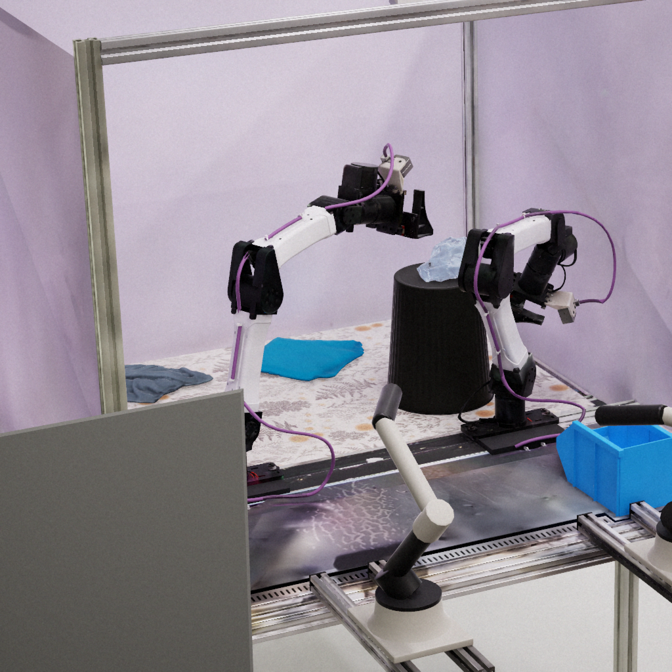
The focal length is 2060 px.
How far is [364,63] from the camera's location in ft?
15.60

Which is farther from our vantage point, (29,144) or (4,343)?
(4,343)

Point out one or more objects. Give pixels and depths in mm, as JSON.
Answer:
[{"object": "bright blue folded cloth", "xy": [308, 354], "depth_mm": 4696}, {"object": "grey blue crumpled cloth", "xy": [159, 382], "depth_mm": 4559}]

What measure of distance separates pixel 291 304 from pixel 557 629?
1.04 m

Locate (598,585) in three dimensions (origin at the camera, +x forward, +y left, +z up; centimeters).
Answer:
(525.3, -67.0, -63.6)

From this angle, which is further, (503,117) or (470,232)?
(503,117)

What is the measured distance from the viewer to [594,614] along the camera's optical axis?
510.9 cm

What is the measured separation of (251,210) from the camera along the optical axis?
15.610 feet

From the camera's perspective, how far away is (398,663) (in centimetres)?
330.6

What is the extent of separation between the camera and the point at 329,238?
485.9 centimetres

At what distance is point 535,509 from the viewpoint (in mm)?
3901

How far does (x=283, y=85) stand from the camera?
4693 mm

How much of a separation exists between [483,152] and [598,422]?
4.753 ft

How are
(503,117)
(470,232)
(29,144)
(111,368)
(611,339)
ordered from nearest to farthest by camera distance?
(111,368), (29,144), (470,232), (611,339), (503,117)

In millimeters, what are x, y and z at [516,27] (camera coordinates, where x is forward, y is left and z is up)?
(4637, -405, 693)

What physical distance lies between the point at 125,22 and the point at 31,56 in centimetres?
83.3

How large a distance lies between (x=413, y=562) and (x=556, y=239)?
3.654 ft

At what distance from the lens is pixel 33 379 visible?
4.11m
